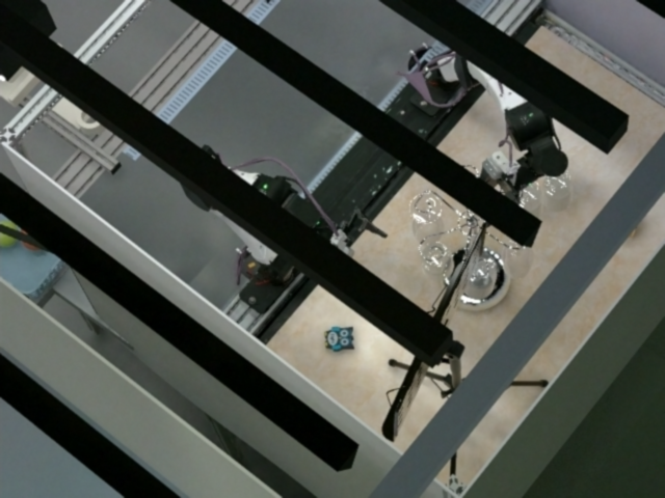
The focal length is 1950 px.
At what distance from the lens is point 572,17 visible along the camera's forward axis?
15.001 feet

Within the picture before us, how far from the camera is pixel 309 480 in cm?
414.6

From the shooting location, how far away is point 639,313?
11.628 ft

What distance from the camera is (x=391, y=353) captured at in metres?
4.28

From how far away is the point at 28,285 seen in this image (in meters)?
4.39

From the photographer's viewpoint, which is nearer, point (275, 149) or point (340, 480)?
point (340, 480)

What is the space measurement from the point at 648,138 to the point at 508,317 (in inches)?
21.11

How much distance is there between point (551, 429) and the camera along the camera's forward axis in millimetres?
3509

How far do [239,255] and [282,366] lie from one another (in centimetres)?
106.8

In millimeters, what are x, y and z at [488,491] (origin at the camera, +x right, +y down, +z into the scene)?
(270, 420, 3369)

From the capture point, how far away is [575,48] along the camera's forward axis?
451.5 cm

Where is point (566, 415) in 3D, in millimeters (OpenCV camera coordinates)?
(428, 305, 3558)

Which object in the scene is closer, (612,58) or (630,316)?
(630,316)

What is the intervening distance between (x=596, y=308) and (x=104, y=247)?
3.984ft

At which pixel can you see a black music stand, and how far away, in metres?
(391, 429), 3.760 metres

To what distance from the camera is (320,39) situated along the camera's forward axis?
14.985 feet

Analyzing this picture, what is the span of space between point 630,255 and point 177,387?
1.05 meters

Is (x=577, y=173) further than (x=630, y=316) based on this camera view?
Yes
